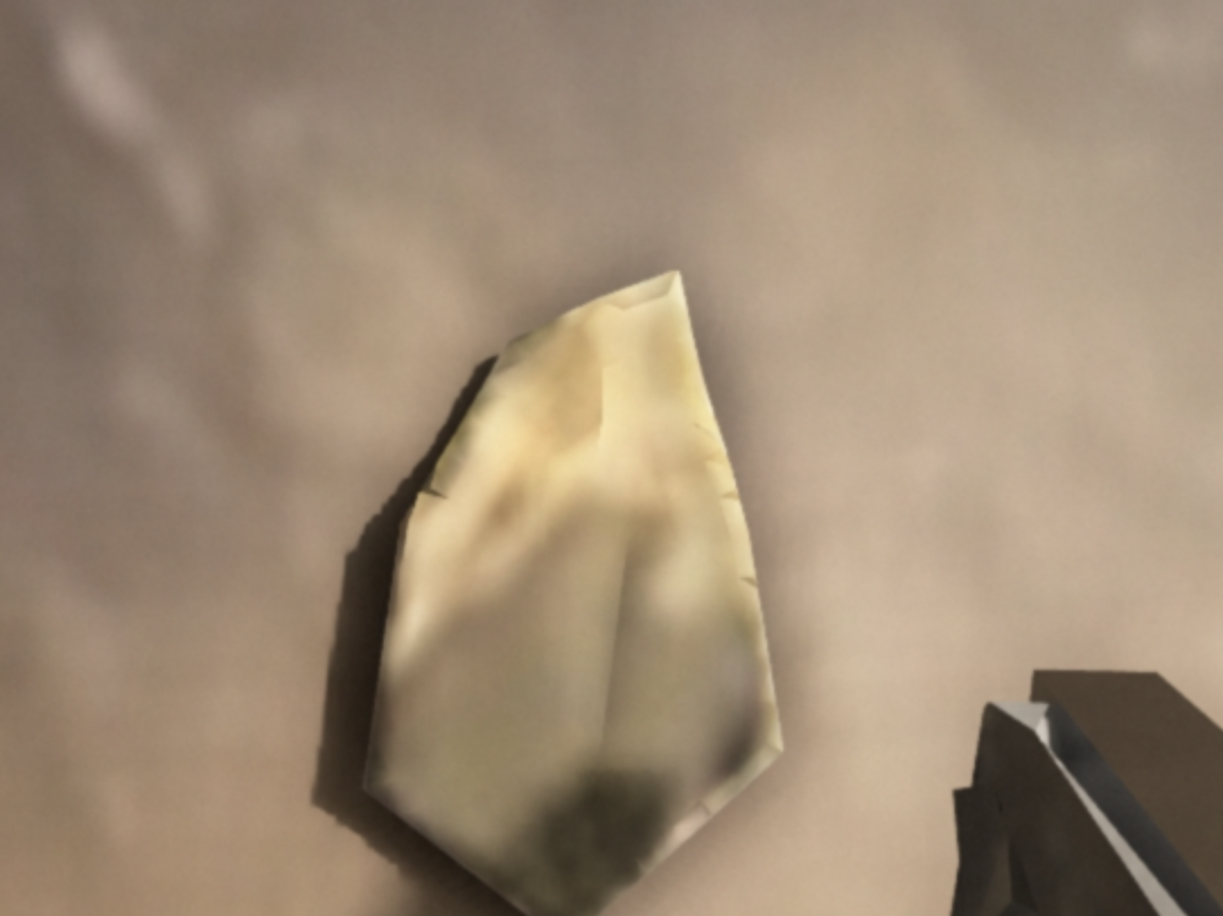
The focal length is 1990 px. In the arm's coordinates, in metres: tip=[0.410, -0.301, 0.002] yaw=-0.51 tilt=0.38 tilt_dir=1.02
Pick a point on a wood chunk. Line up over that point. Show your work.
Wood chunk: at (610, 677)
Spot straight below the gripper: (411, 818)
Error right in the picture ≈ 0.011 m
Error up in the picture ≈ 0.007 m
Picture right, in the arm's axes = (cos(yaw), sin(yaw)) = (cos(-0.51), sin(-0.51)) = (0.873, -0.488)
Picture up, in the arm's axes = (-sin(yaw), cos(yaw)) = (0.488, 0.873)
Move = error right · picture right + error up · picture up = 0.011 · (0.873, -0.488) + 0.007 · (0.488, 0.873) = (0.013, 0.001) m
Goal = tip + move = (0.410, -0.301) + (0.013, 0.001) = (0.423, -0.300) m
Length of the move = √(0.013² + 0.001²) = 0.013 m
Already lined up (within 0.02 m)? 0.013 < 0.02, so yes
